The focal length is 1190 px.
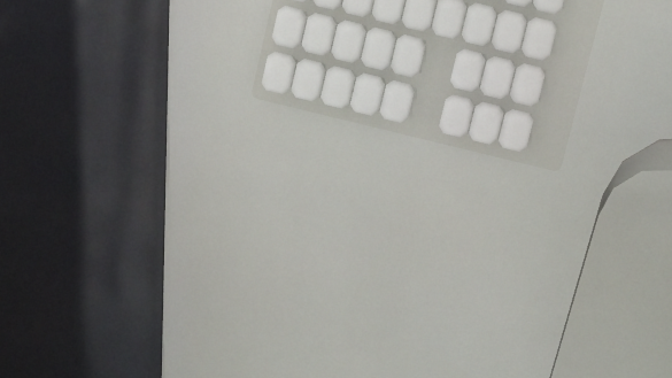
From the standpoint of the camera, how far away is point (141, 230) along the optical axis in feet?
0.994

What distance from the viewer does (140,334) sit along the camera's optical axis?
0.305 metres

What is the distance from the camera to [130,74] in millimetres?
300

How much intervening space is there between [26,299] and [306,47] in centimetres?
9.6

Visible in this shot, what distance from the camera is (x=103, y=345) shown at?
306 millimetres

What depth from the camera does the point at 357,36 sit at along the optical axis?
29.4 cm

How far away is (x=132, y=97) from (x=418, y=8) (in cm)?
7.4

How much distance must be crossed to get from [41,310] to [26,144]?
4.2 centimetres

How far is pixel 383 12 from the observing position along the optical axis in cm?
29.3

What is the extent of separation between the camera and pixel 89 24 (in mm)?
300

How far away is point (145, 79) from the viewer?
30.0 centimetres

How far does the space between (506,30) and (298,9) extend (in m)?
0.051

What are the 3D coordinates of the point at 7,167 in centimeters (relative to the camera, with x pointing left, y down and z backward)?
(8.3, -0.5, -30.5)

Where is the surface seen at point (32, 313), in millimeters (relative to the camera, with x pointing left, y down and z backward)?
(77, 32, -307)

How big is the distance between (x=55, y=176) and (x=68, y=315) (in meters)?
0.036

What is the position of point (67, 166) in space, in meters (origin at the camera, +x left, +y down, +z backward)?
(0.067, -0.006, -0.303)

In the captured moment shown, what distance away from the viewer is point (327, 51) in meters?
0.295

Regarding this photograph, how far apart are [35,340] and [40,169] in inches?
1.73
